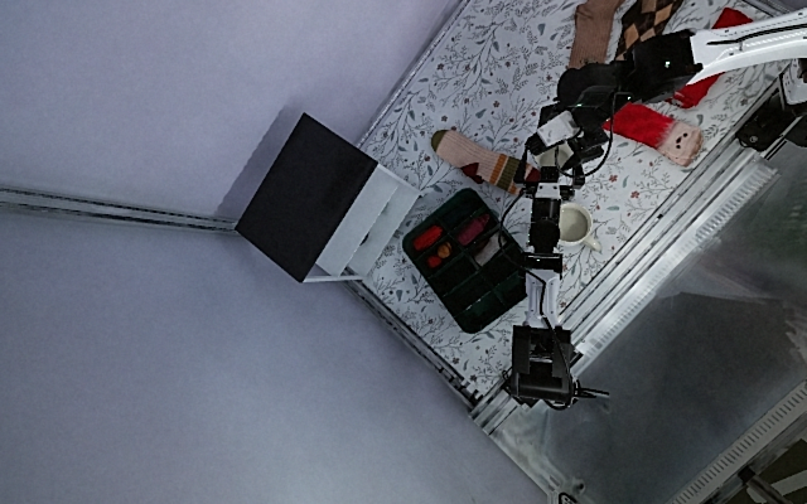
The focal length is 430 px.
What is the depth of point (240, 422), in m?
0.60
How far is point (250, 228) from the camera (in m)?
0.92
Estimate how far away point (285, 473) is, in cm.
57.9
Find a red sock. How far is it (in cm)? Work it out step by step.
Location: (686, 136)
Opposite edges: (650, 147), (665, 116)
Size in the image = √((665 - 650)² + (147 - 116)²) = 34 px
Real size ≈ 8.0 cm
Depth = focal length · real size / size in the image = 430 · 8.0 / 34 = 101.2 cm
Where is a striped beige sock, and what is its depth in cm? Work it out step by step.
Location: (487, 165)
Opposite edges: (471, 177), (484, 147)
Size in the image = √((484 - 471)² + (177 - 147)²) = 33 px
Real size ≈ 8.9 cm
Depth = focal length · real size / size in the image = 430 · 8.9 / 33 = 116.0 cm
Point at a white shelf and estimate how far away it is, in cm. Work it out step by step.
Location: (320, 190)
Opposite edges: (285, 272), (364, 153)
Size in the image = √((364 - 285)² + (272 - 153)²) = 143 px
Real size ≈ 29.3 cm
Depth = focal length · real size / size in the image = 430 · 29.3 / 143 = 88.1 cm
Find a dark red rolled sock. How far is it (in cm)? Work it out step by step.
Location: (463, 233)
Opposite edges: (459, 241), (487, 214)
Size in the image = √((487 - 459)² + (241 - 214)²) = 39 px
Real size ≈ 9.8 cm
Depth = focal length · real size / size in the image = 430 · 9.8 / 39 = 108.1 cm
